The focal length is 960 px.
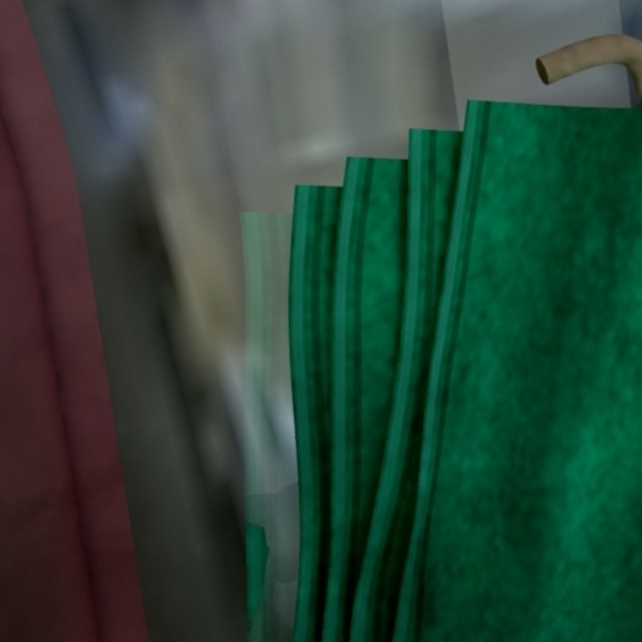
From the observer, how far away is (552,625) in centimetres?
16.9

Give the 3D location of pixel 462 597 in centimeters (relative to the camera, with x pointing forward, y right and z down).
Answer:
(16.8, 2.5, 4.8)

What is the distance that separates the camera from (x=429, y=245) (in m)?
0.162

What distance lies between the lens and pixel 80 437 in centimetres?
15.9

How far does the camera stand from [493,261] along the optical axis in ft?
0.531

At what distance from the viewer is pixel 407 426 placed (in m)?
0.165

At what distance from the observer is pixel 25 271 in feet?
0.495

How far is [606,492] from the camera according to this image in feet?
0.553

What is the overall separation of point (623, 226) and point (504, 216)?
2.0 cm

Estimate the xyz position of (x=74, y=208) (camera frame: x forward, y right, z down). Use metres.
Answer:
(0.153, -0.039, -0.018)

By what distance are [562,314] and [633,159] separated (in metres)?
0.029

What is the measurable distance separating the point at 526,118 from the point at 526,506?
0.219 feet

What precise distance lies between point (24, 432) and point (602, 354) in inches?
3.72

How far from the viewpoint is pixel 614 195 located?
0.160m

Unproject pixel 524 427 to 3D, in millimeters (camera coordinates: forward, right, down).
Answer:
(164, 35, 18)

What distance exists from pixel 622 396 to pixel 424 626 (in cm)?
5.2

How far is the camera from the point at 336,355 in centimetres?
16.4
